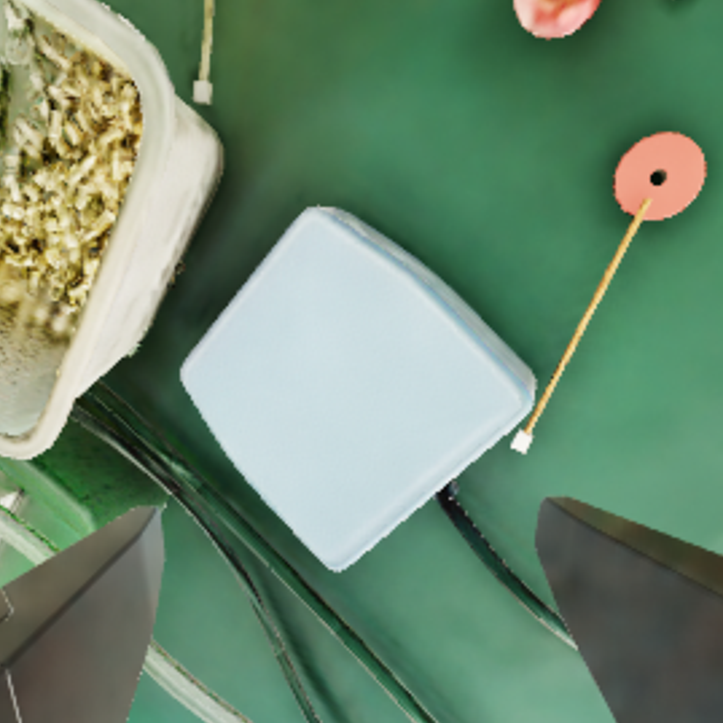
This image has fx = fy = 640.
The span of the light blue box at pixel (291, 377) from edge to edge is 3.5 inches.
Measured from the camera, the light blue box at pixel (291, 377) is 7.3 inches away.
